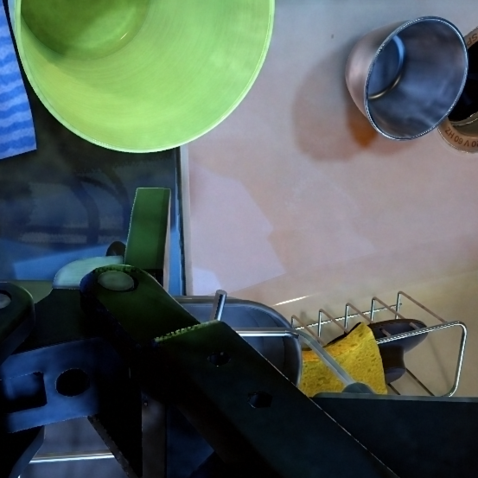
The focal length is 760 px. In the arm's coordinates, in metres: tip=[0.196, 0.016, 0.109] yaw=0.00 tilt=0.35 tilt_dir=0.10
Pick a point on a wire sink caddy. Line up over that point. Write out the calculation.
Wire sink caddy: at (445, 322)
Going straight down, the gripper lands at: (186, 120)
Offset right in the picture ≈ 0.254 m
Offset up in the picture ≈ -0.209 m
Picture right, in the arm's axes = (cos(yaw), sin(yaw)) = (cos(0.00), sin(0.00)) = (1.000, 0.000)
Picture up, in the arm's axes = (-sin(yaw), cos(yaw)) = (0.000, 1.000)
Move = offset right * picture right + offset up * picture up = 0.254 * (1.000, 0.000) + (-0.209) * (0.000, 1.000) = (0.254, -0.209) m
Goal = tip + move = (0.196, 0.016) + (0.254, -0.209) = (0.450, -0.193) m
Distance to move = sqrt(0.254^2 + (-0.209)^2) = 0.329 m
Lined up before moving (within 0.02 m)? 0.329 >= 0.02, so no
